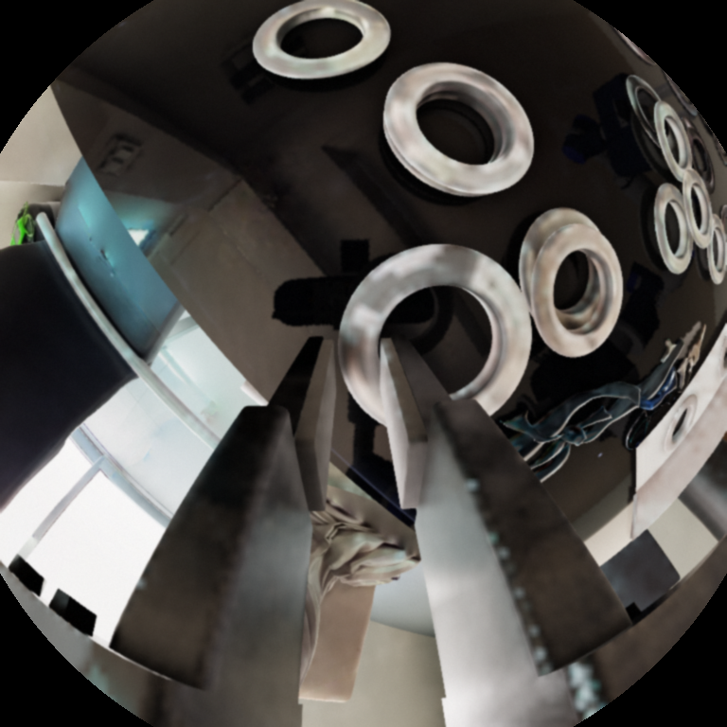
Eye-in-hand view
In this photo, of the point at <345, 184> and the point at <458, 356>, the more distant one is the point at <458, 356>.
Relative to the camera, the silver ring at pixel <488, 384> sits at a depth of 9.2 cm.
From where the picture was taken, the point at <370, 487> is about 16.2 cm away.
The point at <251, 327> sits 12.7 cm from the camera.
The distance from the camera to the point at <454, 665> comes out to 2.0 cm.
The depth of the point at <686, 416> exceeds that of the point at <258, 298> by 4.0 cm.
